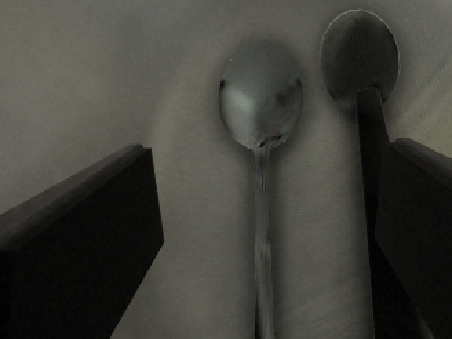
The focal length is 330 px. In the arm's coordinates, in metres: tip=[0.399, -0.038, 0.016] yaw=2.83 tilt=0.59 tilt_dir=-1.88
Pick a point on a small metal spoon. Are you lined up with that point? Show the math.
Small metal spoon: at (274, 110)
Spot straight below the gripper: (270, 216)
Gap right in the image ≈ 0.003 m
Gap up in the image ≈ 0.045 m
Image right, in the arm's axes = (cos(yaw), sin(yaw)) = (cos(2.83), sin(2.83)) = (-0.952, 0.307)
Image up, in the arm's axes = (-sin(yaw), cos(yaw)) = (-0.307, -0.952)
Move = gap right × image right + gap up × image up = 0.003 × (-0.952, 0.307) + 0.045 × (-0.307, -0.952) = (-0.017, -0.042) m
Goal = tip + move = (0.399, -0.038) + (-0.017, -0.042) = (0.382, -0.080) m
Distance to move = √((-0.017)² + (-0.042)²) = 0.045 m
Lined up (within 0.02 m)? 0.045 ≥ 0.02, so no
